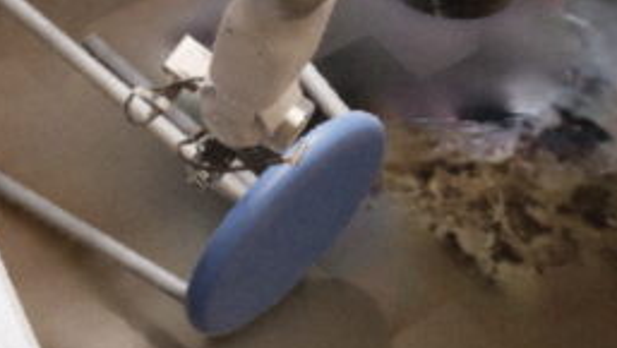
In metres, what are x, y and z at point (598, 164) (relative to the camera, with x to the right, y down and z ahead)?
(0.395, -0.013, 3.177)

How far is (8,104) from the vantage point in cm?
294.2

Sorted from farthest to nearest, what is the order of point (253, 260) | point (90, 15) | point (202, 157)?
point (90, 15) → point (253, 260) → point (202, 157)

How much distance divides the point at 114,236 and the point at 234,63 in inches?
31.10

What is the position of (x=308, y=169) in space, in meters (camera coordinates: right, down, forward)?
(0.000, -0.005, 2.582)

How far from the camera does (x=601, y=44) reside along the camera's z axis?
334.7 cm

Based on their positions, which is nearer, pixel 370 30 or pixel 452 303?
pixel 452 303

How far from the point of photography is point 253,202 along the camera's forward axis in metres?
2.554

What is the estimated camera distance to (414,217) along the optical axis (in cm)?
301.1

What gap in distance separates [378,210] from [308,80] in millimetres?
335

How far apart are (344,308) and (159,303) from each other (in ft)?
0.781

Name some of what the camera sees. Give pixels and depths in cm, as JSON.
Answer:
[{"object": "stool", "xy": [325, 183], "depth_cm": 266.4}]

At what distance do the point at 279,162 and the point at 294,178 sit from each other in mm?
294

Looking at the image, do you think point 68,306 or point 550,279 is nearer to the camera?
point 68,306

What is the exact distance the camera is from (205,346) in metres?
2.769

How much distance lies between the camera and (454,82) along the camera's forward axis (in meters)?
3.205

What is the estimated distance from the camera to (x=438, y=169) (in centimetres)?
308.3

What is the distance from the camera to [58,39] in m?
2.607
